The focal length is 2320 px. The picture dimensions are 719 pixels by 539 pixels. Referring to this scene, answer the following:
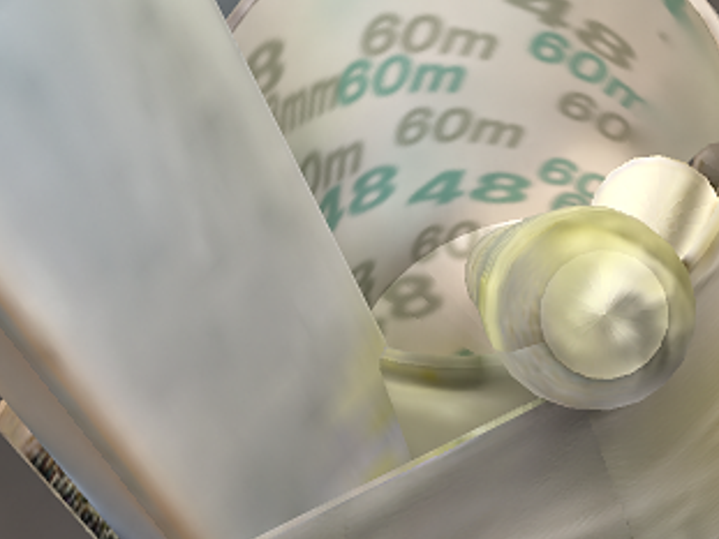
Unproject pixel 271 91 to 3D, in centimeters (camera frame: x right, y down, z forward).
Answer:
(-1.4, -2.9, 37.4)

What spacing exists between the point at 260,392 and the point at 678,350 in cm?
6.7

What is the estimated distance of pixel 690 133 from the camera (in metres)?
0.380

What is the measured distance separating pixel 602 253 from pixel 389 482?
7.3 cm

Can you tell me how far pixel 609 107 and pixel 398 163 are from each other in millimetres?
41

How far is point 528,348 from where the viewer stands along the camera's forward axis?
0.254 meters

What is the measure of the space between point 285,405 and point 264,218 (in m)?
0.036

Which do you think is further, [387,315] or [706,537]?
[387,315]

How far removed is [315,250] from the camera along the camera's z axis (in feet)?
0.964

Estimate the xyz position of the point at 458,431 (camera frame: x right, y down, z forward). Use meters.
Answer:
(0.014, 0.023, 0.330)

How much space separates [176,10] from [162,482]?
0.072 meters

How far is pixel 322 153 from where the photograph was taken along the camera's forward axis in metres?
0.395

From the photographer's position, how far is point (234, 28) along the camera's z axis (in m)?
0.357

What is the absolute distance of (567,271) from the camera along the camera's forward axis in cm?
25.0

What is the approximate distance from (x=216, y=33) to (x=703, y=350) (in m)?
0.104

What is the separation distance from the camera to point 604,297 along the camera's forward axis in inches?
9.86

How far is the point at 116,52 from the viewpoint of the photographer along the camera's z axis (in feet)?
0.805

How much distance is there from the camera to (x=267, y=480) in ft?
1.033

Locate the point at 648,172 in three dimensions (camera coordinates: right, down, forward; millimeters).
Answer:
(41, -14, 325)

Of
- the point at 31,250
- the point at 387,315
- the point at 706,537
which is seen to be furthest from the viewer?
the point at 387,315

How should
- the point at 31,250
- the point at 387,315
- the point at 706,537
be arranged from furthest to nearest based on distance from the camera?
the point at 387,315, the point at 706,537, the point at 31,250

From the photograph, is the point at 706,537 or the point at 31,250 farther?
the point at 706,537
